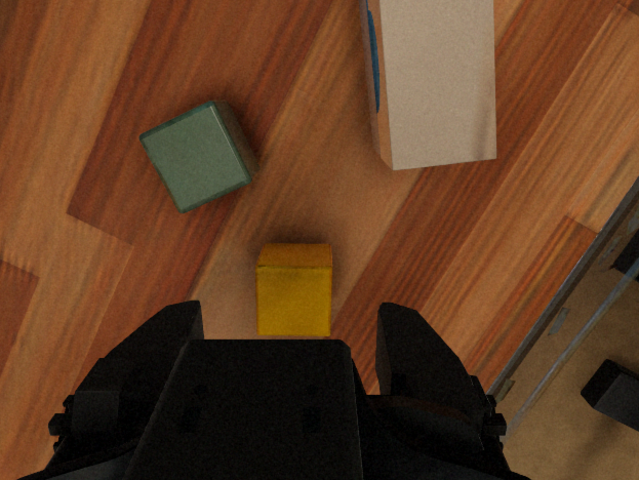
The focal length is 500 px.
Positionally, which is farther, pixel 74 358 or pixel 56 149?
pixel 74 358

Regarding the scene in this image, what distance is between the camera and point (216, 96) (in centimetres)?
19.2

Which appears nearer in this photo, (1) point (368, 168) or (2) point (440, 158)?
(2) point (440, 158)

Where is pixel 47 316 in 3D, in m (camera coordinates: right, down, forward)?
(-0.119, 0.033, 0.218)

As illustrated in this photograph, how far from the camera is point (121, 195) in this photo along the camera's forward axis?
20.3 cm

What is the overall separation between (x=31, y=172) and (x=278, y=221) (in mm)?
101

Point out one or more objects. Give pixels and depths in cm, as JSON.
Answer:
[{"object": "green cube", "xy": [204, 143], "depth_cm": 16.8}, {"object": "yellow cube", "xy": [288, 280], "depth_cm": 18.1}]

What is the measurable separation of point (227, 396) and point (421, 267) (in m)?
0.151

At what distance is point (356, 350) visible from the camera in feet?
0.728

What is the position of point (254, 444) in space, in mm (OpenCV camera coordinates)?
(-8, 26, 62)

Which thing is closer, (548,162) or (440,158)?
(440,158)

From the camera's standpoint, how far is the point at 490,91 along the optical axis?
13.5 cm

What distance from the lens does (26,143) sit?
0.647ft

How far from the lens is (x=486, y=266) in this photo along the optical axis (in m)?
0.211

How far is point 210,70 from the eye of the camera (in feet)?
0.621

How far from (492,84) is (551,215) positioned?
9.1 cm

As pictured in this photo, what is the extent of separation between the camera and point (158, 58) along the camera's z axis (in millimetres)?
188

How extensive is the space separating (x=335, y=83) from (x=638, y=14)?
0.373ft
